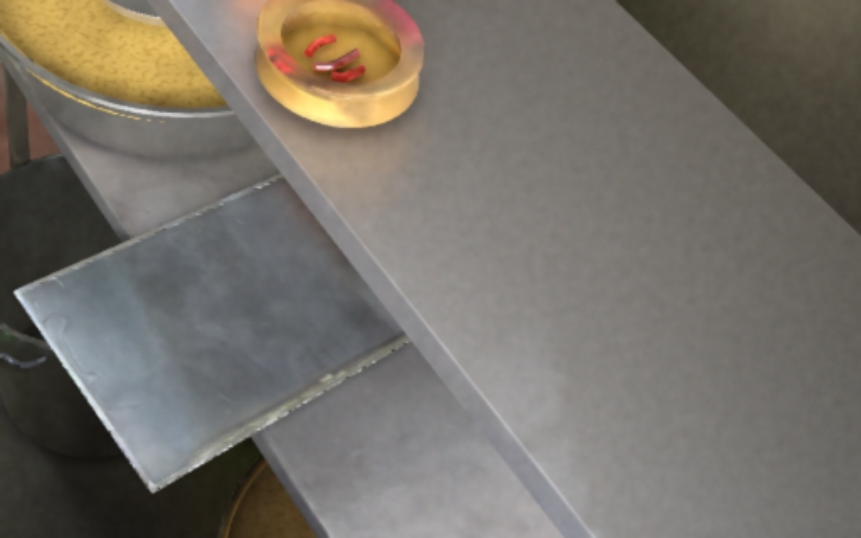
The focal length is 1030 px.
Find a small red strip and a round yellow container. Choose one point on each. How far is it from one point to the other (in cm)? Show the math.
Small red strip: at (343, 61), depth ≈ 94.3 cm
Round yellow container: at (402, 51), depth ≈ 92.6 cm
Gap in the image plane ≈ 5.5 cm
Depth gap = 94.3 - 92.6 = 1.7 cm
Total distance = √(gap in the image plane² + depth gap²) = √(5.5² + 1.7²) = 5.8 cm
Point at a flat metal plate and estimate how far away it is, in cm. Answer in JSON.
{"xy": [197, 357], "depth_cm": 123.6}
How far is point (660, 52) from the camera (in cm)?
108.1
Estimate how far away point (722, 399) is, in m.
0.830
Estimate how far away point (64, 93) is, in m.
1.275
